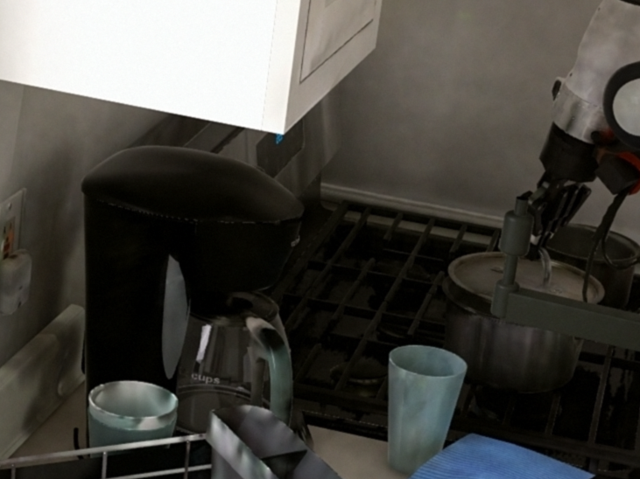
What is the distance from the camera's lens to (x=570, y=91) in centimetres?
214.8

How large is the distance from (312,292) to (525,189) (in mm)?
563

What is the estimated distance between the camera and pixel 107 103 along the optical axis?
219.0 cm

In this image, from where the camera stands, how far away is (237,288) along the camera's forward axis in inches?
77.15

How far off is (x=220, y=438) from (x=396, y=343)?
0.732 meters

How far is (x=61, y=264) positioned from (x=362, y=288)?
683 mm

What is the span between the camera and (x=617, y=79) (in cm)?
202.7

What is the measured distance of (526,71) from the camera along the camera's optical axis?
2.871 m

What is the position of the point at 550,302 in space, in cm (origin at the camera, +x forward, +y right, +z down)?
(173.6, 21.6, 6.0)

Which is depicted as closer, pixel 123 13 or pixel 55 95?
pixel 123 13

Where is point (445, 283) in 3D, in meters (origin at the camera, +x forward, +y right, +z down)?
(2.298, 0.156, 0.055)

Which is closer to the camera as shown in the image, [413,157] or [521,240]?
[521,240]

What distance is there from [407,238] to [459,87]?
251 mm

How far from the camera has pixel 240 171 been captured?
2.002m

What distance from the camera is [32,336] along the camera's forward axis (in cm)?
209.5

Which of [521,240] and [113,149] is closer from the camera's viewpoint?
[521,240]

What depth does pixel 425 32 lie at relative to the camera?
289.1 centimetres
